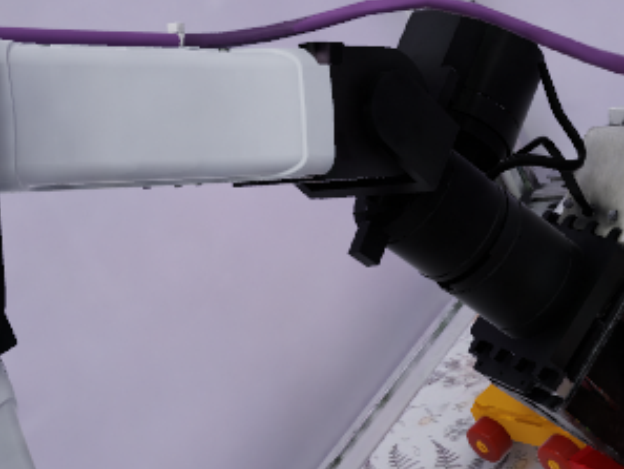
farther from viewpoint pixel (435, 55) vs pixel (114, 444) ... Pixel (114, 444).
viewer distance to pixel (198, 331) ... 112.2 centimetres.
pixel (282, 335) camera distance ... 118.2 centimetres.
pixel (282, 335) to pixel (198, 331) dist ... 8.3 centimetres.
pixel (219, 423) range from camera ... 113.1 centimetres.
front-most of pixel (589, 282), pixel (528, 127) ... Pixel (589, 282).
